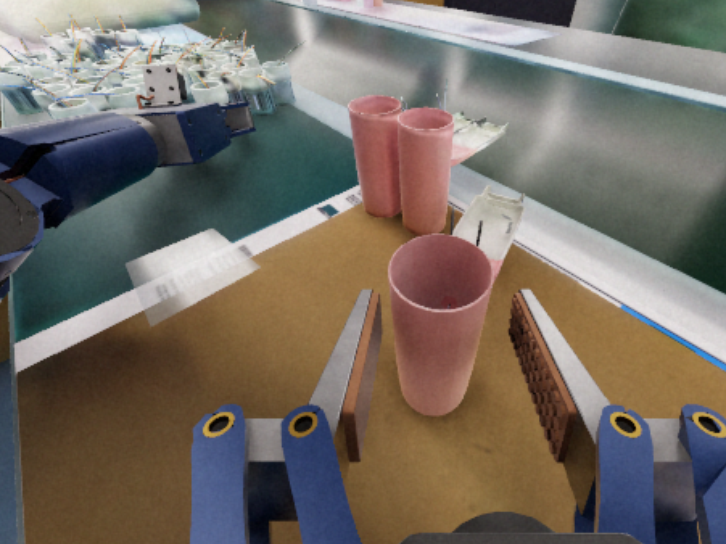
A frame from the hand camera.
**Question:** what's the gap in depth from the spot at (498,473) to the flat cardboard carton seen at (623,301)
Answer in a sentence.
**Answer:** That's about 4.5 centimeters.

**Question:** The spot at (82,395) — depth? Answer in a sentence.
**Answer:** That's 21.7 centimeters.

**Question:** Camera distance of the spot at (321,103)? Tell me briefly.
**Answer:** Estimated at 48.8 centimeters.

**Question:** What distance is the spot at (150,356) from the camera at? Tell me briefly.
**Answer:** Depth: 22.7 centimeters.

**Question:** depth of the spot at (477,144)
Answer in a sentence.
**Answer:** I'd estimate 27.0 centimeters.

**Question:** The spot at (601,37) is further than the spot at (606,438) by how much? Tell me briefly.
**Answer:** Approximately 61.9 centimeters.

